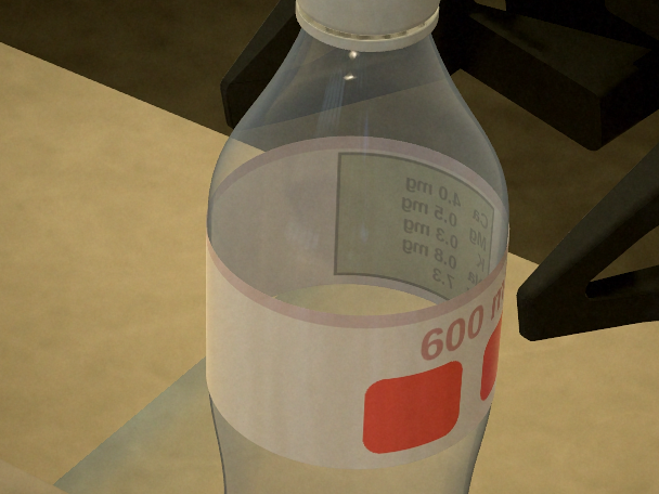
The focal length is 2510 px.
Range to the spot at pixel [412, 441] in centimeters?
Around 56.7 centimeters.
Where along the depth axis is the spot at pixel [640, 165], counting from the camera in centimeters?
That's 53.5 centimeters.
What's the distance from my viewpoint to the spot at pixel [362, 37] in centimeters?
The spot at pixel [362, 37] sits about 52.4 centimeters away.
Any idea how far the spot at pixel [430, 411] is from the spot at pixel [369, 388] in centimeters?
1.8 centimeters
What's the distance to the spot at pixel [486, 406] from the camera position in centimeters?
Depth: 58.4 centimeters.
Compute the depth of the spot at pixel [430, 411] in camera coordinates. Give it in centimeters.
The camera is 56.4 centimeters from the spot at pixel [430, 411].
